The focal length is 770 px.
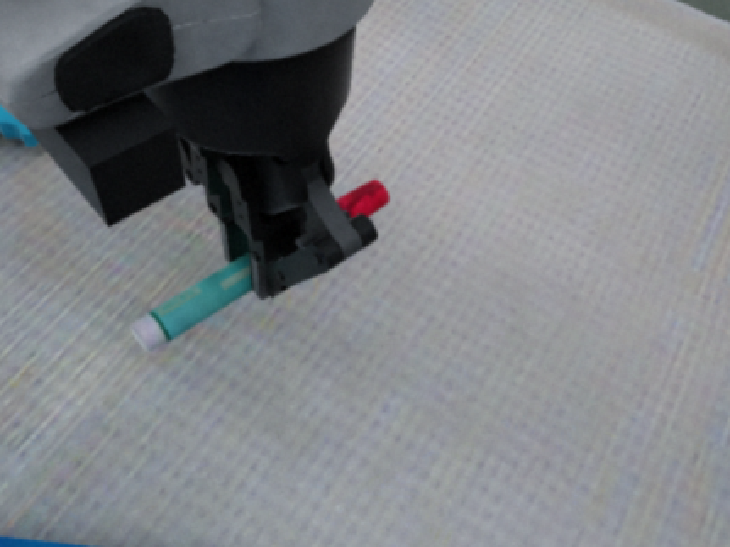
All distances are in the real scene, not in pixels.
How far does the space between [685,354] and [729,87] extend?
0.28 metres

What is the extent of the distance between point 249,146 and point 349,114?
32.9cm

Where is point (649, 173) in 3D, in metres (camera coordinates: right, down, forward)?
(0.215, -0.075, 0.574)

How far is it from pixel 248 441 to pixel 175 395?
0.165 feet

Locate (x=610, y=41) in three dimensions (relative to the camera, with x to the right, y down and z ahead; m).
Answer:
(0.211, -0.199, 0.656)

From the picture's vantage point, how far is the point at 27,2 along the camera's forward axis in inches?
7.45

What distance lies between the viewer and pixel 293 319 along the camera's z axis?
1.564 ft

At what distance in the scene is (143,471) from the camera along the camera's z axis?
0.42 m

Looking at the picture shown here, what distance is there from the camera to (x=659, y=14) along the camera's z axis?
26.93 inches

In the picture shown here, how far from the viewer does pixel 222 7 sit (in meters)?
0.20

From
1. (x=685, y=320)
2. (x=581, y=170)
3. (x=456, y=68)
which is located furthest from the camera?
(x=456, y=68)

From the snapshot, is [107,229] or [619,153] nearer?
[107,229]

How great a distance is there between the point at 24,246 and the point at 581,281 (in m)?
0.36

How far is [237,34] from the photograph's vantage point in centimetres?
20.9

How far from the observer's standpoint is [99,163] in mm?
199

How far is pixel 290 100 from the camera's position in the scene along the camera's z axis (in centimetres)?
24.8

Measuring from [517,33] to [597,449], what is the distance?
0.37 m

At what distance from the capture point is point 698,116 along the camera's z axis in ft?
2.02

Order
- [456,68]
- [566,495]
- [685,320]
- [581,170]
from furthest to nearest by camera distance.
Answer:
[456,68], [581,170], [685,320], [566,495]

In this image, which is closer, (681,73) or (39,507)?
(39,507)

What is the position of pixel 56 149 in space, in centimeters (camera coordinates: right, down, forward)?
(-8.5, -3.4, 21.8)

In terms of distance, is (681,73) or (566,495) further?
(681,73)

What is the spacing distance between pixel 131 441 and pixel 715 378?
356mm
